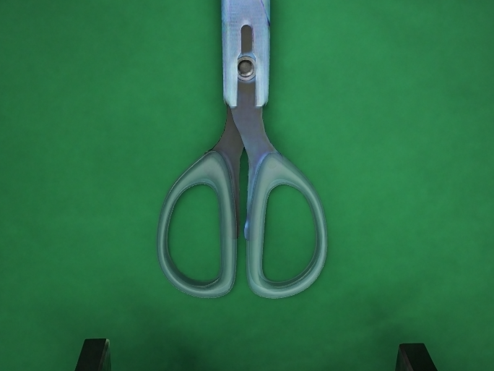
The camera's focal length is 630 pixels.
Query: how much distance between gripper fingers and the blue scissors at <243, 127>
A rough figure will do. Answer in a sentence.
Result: The blue scissors at <243, 127> is located 0.08 metres from the end effector's fingertips.
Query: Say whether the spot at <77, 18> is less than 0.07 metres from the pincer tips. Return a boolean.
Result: False
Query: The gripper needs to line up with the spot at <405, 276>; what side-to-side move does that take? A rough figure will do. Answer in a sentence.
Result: The off-center distance of the spot at <405, 276> from the gripper centerline is 0.06 metres right.
